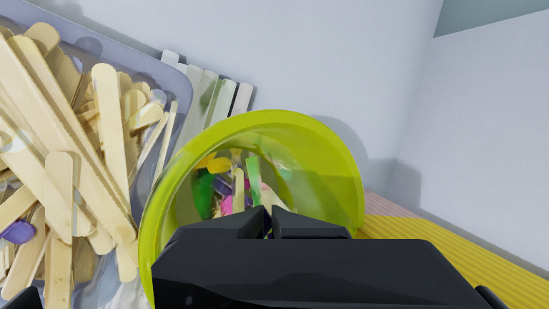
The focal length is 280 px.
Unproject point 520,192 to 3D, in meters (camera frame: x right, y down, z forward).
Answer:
(0.190, 0.030, 0.216)

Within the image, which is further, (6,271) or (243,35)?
(243,35)

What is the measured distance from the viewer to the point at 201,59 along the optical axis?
8.31 inches

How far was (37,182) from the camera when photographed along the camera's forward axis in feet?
0.380

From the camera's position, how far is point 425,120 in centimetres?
30.1

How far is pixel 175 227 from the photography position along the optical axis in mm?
190

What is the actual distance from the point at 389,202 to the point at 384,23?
0.180 m

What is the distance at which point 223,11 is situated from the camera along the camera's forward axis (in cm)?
21.4

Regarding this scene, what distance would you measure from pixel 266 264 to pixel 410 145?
29.0 centimetres

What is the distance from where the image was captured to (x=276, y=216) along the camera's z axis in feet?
0.332

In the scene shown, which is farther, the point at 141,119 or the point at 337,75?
the point at 337,75

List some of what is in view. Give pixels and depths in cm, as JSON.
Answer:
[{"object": "glue stick", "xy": [201, 96], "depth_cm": 19.5}, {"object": "popsicle stick", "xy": [63, 234], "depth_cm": 12.3}, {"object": "craft stick", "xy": [111, 144], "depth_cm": 12.9}]

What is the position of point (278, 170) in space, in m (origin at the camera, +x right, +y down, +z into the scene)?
(0.003, 0.013, 0.218)

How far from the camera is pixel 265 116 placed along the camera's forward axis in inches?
5.31

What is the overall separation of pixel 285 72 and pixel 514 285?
0.680 feet

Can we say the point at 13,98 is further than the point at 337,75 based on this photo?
No

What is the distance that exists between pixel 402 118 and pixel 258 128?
9.22 inches

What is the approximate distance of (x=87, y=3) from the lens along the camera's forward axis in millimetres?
176
